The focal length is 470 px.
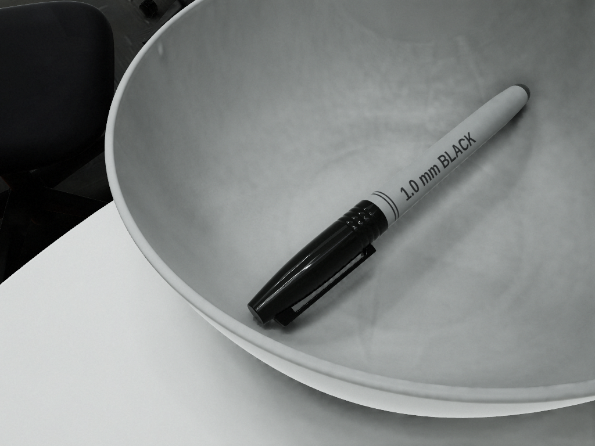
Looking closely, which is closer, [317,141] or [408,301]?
[408,301]

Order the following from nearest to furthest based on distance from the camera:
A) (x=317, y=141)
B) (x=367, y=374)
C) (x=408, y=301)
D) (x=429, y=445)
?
(x=367, y=374) < (x=429, y=445) < (x=408, y=301) < (x=317, y=141)

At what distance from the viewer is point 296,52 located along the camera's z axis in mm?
194

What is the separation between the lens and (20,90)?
0.753 meters

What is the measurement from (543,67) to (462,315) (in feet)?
0.337

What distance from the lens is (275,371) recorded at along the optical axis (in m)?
0.149

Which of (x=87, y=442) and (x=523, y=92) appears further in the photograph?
(x=523, y=92)

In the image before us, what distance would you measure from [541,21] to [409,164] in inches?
3.02

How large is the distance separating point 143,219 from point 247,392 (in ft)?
0.216

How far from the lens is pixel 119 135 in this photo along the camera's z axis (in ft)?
0.407

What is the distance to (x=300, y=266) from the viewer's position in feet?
0.450

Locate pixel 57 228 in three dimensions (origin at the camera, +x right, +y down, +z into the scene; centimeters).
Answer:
(-60.3, 1.4, 117.8)

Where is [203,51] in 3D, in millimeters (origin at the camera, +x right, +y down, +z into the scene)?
(-34, -61, 166)

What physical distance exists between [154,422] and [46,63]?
833 mm

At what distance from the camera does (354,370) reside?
0.253ft

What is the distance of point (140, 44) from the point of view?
168.7cm

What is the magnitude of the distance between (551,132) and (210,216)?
13.3 cm

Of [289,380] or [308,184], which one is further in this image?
[308,184]

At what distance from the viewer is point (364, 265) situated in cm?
16.4

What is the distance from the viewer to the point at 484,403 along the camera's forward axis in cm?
7.4

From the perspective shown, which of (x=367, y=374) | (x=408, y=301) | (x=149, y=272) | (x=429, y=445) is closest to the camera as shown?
(x=367, y=374)

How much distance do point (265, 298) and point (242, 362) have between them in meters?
0.031

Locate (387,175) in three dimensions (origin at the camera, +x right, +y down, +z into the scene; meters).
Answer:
(0.036, -0.019, 0.189)
